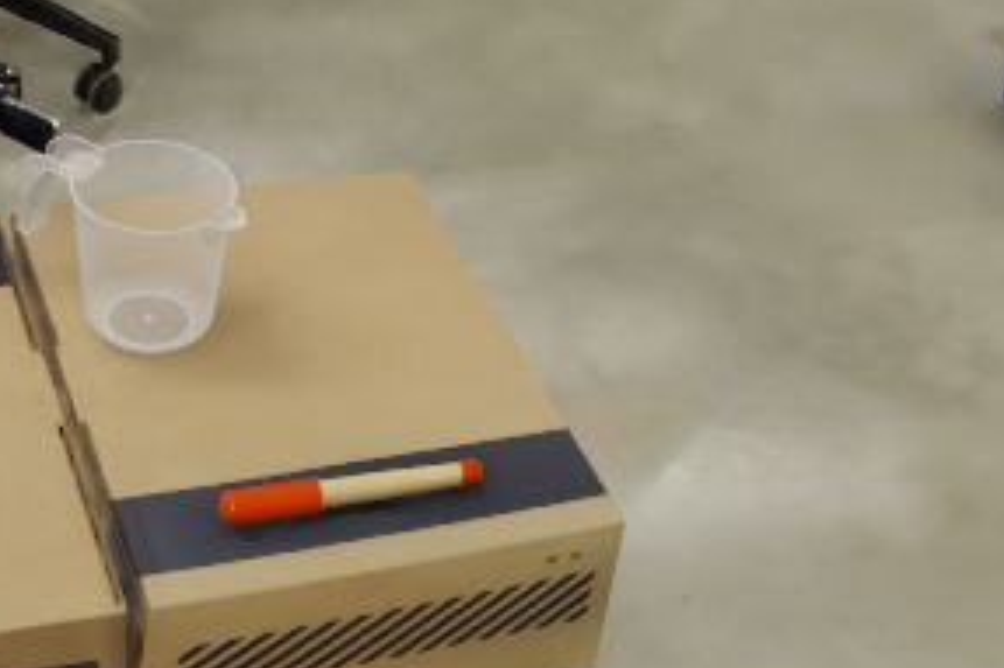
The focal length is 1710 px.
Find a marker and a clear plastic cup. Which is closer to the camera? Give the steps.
Marker: pixel (365, 487), depth: about 81.7 cm
Clear plastic cup: pixel (152, 225), depth: about 91.5 cm
Comparison: 81.7 < 91.5
Closer: marker
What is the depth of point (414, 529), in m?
0.818
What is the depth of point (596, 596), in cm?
86.8
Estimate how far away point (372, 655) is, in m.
0.834
